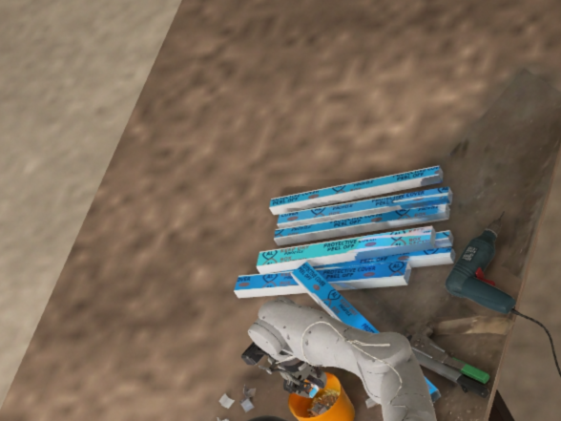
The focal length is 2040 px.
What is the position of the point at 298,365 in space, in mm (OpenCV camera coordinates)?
(35, 310, 4097)

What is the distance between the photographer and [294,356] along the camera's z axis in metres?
4.037

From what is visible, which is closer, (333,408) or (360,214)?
(333,408)

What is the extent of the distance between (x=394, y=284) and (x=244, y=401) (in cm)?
41.5

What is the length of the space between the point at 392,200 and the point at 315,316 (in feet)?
2.443

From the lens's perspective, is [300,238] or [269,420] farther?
[300,238]

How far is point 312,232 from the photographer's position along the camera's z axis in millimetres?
4646

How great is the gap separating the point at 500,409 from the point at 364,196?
0.582 metres

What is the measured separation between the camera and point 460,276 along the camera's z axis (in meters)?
4.334

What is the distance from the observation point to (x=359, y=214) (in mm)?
4636

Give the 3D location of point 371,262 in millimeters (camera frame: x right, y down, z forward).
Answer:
(201, 114, 4506)

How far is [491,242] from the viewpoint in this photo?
4.379 metres

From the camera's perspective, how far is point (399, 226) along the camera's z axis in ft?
15.024

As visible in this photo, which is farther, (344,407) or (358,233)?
(358,233)

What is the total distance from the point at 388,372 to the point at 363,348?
8.1cm

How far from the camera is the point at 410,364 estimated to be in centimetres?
374.2

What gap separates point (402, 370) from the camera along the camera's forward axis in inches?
146.27
